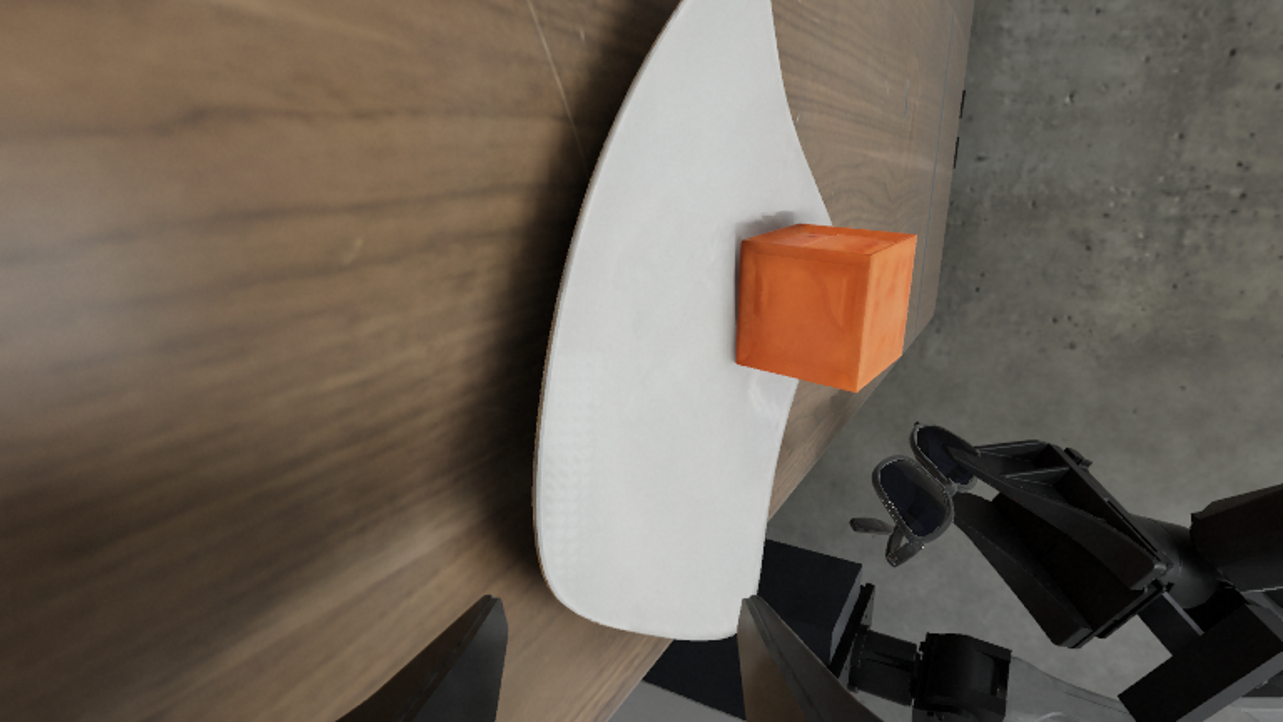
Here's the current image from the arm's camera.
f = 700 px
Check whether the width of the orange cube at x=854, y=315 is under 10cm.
Yes
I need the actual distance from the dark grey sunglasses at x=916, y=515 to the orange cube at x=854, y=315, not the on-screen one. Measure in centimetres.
Around 14.8cm
